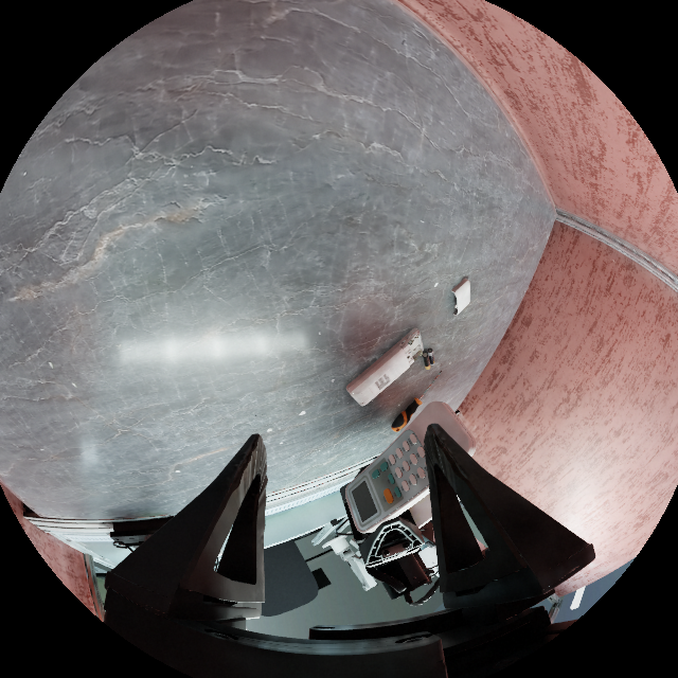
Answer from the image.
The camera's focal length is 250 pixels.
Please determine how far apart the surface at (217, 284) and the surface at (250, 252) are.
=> It comes to 1.3 inches.
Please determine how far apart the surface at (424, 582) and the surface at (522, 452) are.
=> It comes to 24.4 inches.
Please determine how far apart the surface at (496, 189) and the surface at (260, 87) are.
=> It comes to 12.8 inches.
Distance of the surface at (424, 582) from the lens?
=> Around 8.0 inches.
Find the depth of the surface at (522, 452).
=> Roughly 23.6 inches from the viewpoint.
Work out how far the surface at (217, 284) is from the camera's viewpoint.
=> 6.8 inches or so.
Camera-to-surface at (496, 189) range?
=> Roughly 10.6 inches.
